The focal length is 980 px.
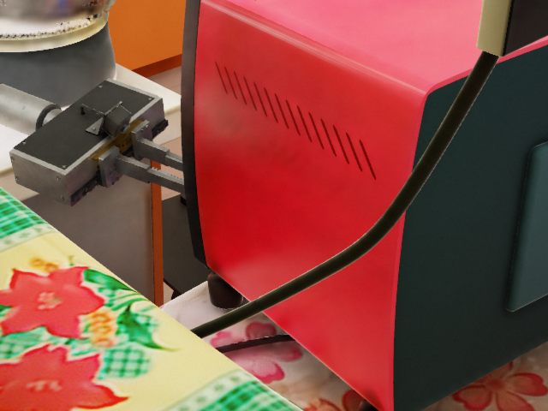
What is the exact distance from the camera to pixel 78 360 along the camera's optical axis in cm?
53.7

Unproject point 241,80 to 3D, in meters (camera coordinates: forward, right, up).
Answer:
(0.825, -0.028, 0.105)

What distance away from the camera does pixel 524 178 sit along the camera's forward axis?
77.5 centimetres

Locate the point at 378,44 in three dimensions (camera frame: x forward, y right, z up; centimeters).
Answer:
(72.3, 7.7, 11.8)

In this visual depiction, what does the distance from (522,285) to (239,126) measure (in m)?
0.274

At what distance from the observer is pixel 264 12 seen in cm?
79.5

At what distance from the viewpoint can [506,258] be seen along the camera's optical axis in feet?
2.645

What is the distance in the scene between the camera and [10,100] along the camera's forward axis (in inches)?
42.55

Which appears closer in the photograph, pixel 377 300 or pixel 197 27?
pixel 377 300

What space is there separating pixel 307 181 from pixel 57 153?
0.334 meters

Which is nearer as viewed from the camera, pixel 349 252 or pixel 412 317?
pixel 349 252

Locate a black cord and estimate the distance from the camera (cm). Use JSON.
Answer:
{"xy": [372, 235], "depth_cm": 53.2}

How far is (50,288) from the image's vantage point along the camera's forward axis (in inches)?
23.19

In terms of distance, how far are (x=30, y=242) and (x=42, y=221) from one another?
29mm

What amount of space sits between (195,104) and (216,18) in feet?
0.297

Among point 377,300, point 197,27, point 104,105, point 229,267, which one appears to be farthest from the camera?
point 104,105

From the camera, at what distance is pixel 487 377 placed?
918 mm

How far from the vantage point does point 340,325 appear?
808 millimetres
